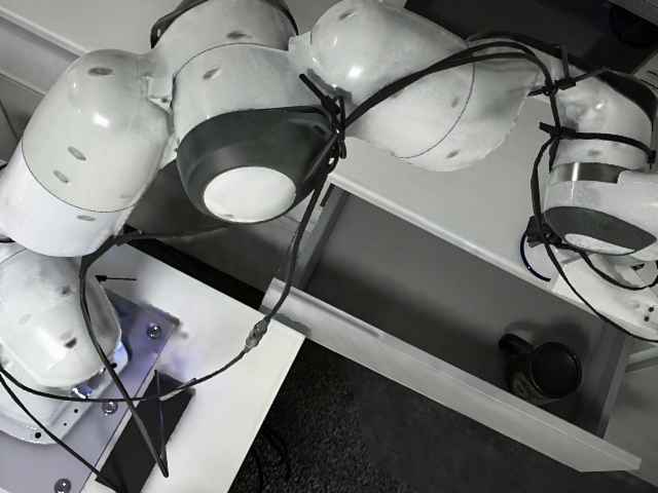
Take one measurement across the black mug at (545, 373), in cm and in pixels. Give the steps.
Physical size ≈ 11.9 cm
Edges: (506, 366), (580, 380)
Size in pixels = √((580 − 506)² + (380 − 366)²) = 75 px
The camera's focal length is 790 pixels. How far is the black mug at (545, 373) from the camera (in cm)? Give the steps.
Depth = focal length × physical size / size in pixels = 790 × 11.9 / 75 = 125.3 cm
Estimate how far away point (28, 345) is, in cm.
74.4
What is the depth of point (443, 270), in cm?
132.1
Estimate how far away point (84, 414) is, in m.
1.094
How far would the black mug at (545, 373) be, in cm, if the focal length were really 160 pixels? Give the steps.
Depth = focal length × physical size / size in pixels = 160 × 11.9 / 75 = 25.4 cm
